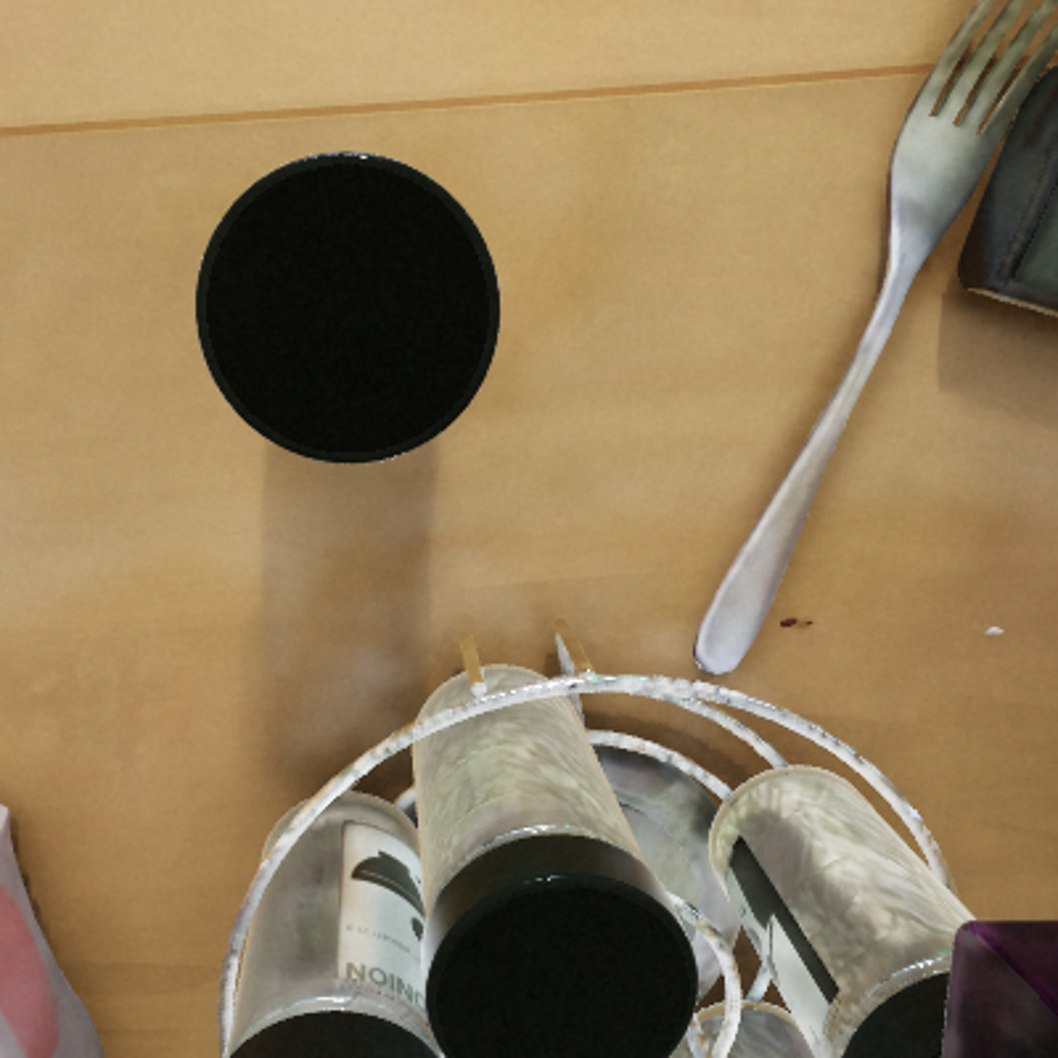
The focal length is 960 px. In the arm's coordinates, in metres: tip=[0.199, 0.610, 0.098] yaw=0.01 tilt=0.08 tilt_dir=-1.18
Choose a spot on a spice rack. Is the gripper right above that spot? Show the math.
Spice rack: pixel (649, 683)
Spot straight below the gripper: (389, 493)
Error right in the image ≈ 0.055 m
Error up in the image ≈ -0.032 m
Image right, in the arm's axes = (cos(yaw), sin(yaw)) = (cos(0.01), sin(0.01)) = (1.000, 0.010)
Image up, in the arm's axes = (-sin(yaw), cos(yaw)) = (-0.010, 1.000)
Move = error right * image right + error up * image up = 0.055 * (1.000, 0.010) + (-0.032) * (-0.010, 1.000) = (0.055, -0.031) m
New position = tip + move = (0.199, 0.610) + (0.055, -0.031) = (0.254, 0.579) m
Length of the move = sqrt(0.055^2 + (-0.031)^2) = 0.063 m
Lined up (within 0.02 m)? 0.063 >= 0.02, so no
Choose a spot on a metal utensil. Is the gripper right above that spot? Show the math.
Metal utensil: pixel (921, 162)
Spot straight below the gripper: (389, 493)
Error right in the image ≈ 0.123 m
Error up in the image ≈ 0.078 m
Image right, in the arm's axes = (cos(yaw), sin(yaw)) = (cos(0.01), sin(0.01)) = (1.000, 0.010)
Image up, in the arm's axes = (-sin(yaw), cos(yaw)) = (-0.010, 1.000)
Move = error right * image right + error up * image up = 0.123 * (1.000, 0.010) + 0.078 * (-0.010, 1.000) = (0.122, 0.079) m
New position = tip + move = (0.199, 0.610) + (0.122, 0.079) = (0.321, 0.689) m
Length of the move = sqrt(0.122^2 + 0.079^2) = 0.145 m
Lined up (within 0.02 m)? 0.145 >= 0.02, so no
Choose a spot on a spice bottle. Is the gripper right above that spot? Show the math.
Spice bottle: pixel (826, 948)
Spot straight below the gripper: (389, 493)
Error right in the image ≈ 0.086 m
Error up in the image ≈ -0.077 m
Image right, in the arm's axes = (cos(yaw), sin(yaw)) = (cos(0.01), sin(0.01)) = (1.000, 0.010)
Image up, in the arm's axes = (-sin(yaw), cos(yaw)) = (-0.010, 1.000)
Move = error right * image right + error up * image up = 0.086 * (1.000, 0.010) + (-0.077) * (-0.010, 1.000) = (0.087, -0.076) m
New position = tip + move = (0.199, 0.610) + (0.087, -0.076) = (0.286, 0.534) m
Length of the move = sqrt(0.087^2 + (-0.076)^2) = 0.116 m
Lined up (within 0.02 m)? 0.116 >= 0.02, so no
